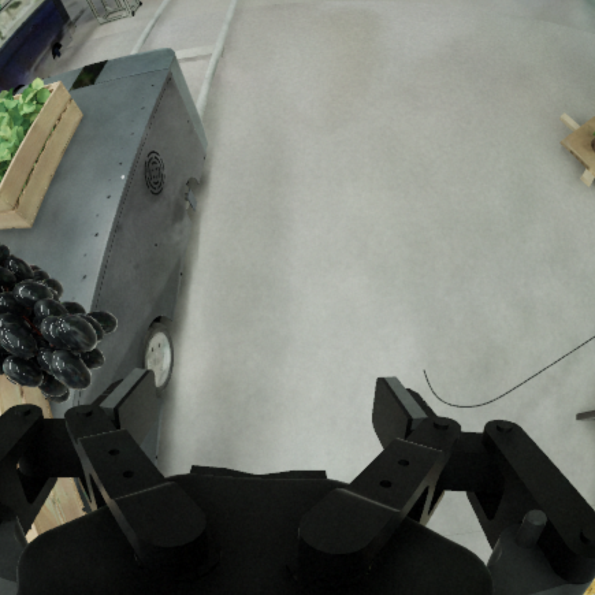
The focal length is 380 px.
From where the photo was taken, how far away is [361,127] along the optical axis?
135.5 centimetres

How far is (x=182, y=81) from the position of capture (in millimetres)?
1016

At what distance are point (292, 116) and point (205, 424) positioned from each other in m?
1.181

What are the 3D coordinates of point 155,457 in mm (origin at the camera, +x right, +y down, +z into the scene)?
(-371, 433, 904)

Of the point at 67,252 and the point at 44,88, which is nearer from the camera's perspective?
the point at 67,252

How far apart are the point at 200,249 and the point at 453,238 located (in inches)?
32.83

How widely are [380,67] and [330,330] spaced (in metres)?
1.244

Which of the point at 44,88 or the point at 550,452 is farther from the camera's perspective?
the point at 550,452

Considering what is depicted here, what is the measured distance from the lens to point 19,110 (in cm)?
68.9

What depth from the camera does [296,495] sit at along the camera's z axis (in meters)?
0.072

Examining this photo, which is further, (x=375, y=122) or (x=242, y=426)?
(x=375, y=122)

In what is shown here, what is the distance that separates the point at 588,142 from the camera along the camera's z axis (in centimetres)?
121.6

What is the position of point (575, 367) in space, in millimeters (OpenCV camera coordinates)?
(872, 238, 964)

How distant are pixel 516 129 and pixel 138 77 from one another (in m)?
1.453

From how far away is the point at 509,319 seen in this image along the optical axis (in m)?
1.044

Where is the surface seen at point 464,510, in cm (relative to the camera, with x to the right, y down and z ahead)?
(45.9, 59.4, 86.7)

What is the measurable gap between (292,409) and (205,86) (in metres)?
1.336

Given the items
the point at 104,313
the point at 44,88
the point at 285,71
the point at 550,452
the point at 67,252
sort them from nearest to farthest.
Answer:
the point at 104,313 → the point at 67,252 → the point at 44,88 → the point at 550,452 → the point at 285,71

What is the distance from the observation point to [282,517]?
2.56 inches

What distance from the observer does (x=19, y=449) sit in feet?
0.237

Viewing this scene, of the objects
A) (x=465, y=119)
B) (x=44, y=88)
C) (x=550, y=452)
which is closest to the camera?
(x=44, y=88)

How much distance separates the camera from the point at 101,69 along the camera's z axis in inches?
37.81

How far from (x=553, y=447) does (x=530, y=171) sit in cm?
99.5
